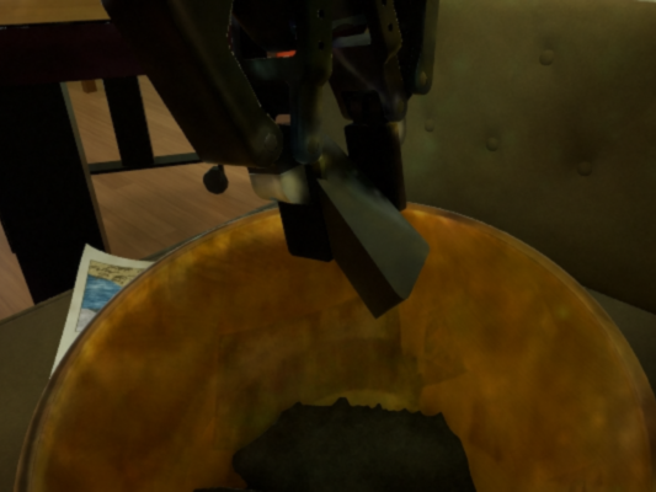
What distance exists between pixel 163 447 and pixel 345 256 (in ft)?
0.68

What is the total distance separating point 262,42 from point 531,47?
1.682ft

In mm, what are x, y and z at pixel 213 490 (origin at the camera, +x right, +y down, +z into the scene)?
(-66, 142, 319)

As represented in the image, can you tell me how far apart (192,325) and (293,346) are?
0.07 m

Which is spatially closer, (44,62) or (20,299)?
(44,62)

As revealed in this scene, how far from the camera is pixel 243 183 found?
196.5 centimetres

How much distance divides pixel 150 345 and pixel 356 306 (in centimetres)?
13.8

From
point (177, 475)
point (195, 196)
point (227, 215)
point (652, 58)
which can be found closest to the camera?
point (177, 475)

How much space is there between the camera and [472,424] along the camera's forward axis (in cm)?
34.3

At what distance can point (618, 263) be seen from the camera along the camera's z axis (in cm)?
59.7

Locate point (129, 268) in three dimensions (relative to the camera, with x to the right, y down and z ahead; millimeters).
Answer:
(-219, 25, 611)

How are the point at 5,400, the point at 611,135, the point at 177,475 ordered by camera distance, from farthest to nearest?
the point at 611,135
the point at 5,400
the point at 177,475

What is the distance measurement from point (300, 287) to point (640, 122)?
1.295 feet

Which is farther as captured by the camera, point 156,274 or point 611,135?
point 611,135

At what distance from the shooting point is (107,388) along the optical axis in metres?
0.30

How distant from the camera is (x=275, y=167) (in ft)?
0.57

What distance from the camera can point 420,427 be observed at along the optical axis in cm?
35.1

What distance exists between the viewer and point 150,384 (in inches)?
13.00

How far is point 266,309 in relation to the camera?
1.241ft

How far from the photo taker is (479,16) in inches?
24.88

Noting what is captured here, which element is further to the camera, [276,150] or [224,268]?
[224,268]

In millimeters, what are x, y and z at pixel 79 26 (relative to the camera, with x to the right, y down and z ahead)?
(-251, -222, 558)

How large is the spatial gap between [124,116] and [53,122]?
111.5 cm
